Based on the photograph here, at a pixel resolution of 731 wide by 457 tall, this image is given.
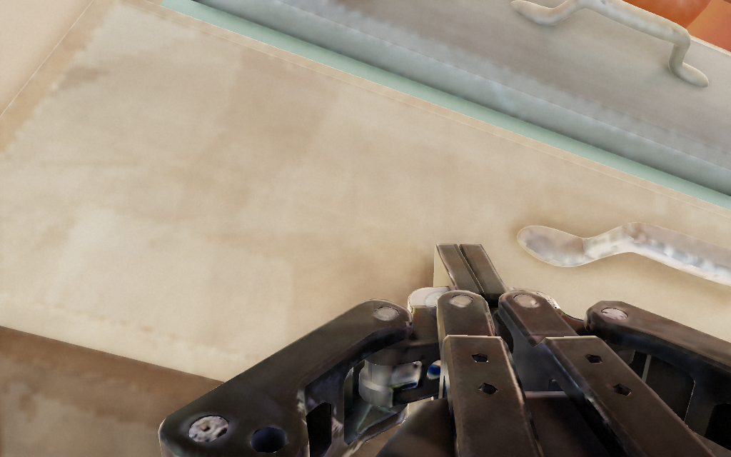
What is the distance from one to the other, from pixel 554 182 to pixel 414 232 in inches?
2.96

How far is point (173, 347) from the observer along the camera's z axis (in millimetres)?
140

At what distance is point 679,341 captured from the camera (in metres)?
0.11

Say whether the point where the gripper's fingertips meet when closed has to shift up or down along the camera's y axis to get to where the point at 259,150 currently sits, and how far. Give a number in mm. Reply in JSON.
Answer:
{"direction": "up", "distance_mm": 41}

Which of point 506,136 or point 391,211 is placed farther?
point 506,136

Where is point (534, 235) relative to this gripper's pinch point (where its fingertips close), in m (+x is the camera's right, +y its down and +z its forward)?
(0.033, -0.012, 0.024)

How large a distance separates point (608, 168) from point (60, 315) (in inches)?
8.80

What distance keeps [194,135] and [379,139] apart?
68 millimetres

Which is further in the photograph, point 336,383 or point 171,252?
point 171,252

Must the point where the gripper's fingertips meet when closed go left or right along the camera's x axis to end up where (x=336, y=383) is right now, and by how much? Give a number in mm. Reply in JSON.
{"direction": "left", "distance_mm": 35}

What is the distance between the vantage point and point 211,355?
14.2 cm

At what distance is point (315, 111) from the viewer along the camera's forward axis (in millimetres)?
201

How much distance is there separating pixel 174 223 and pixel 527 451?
122 mm

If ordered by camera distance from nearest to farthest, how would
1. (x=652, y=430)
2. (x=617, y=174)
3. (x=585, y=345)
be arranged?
(x=652, y=430) → (x=585, y=345) → (x=617, y=174)

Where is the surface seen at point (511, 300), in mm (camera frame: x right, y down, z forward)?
(34, 17, 122)

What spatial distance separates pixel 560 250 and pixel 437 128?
0.07 m

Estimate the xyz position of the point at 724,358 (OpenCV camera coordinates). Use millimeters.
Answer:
(70, 25, 102)

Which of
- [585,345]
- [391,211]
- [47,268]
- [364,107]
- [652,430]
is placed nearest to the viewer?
[652,430]

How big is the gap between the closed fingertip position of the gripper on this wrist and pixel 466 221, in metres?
0.03

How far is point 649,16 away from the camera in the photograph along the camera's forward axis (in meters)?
0.28

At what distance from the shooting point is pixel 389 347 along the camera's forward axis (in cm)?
11.3

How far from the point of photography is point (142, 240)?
0.15m

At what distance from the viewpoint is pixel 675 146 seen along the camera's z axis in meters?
0.27

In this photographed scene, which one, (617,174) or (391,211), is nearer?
(391,211)

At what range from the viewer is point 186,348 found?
0.462 ft

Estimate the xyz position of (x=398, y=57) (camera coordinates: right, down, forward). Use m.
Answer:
(0.016, -0.080, 0.246)

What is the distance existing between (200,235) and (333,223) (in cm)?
4.3
